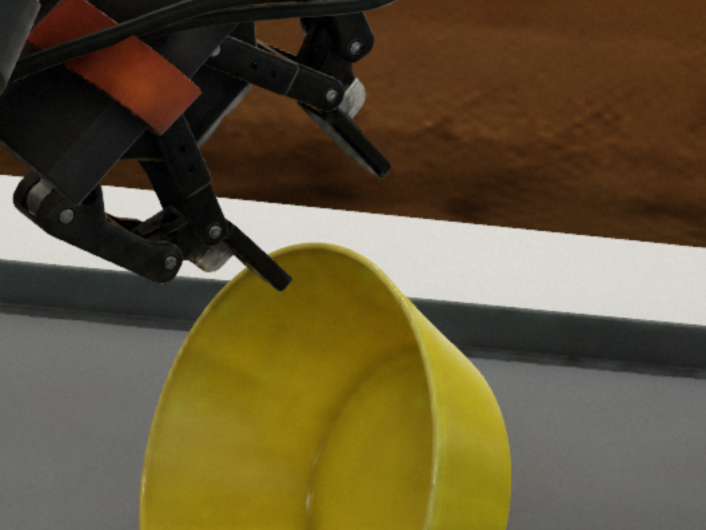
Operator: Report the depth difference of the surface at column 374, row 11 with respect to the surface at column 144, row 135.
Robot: 1.96 meters
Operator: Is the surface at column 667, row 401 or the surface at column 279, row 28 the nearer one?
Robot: The surface at column 667, row 401
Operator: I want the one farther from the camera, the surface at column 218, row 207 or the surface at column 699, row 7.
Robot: The surface at column 699, row 7
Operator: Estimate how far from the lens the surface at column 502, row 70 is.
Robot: 3.05 meters
